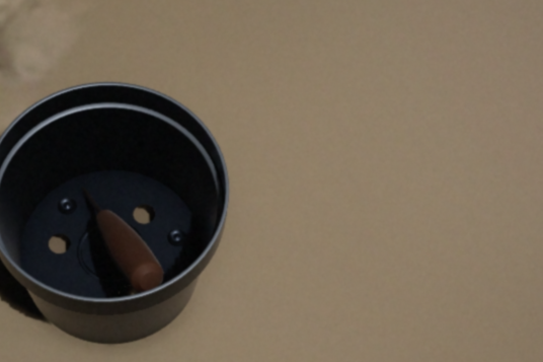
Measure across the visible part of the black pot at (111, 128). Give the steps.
Real size ≈ 15.1 cm
Edge pixels: (42, 314), (162, 93)
Size in the image = √((162 − 42)² + (314 − 93)²) = 251 px
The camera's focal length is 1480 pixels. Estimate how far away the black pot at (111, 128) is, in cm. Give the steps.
Distance from the camera = focal length × real size / size in the image = 1480 × 15.1 / 251 = 89.0 cm
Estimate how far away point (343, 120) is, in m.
0.994
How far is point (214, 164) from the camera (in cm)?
88.3
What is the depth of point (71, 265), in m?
0.927
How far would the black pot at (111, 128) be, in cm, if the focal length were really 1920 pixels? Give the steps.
Distance from the camera = focal length × real size / size in the image = 1920 × 15.1 / 251 = 115.5 cm
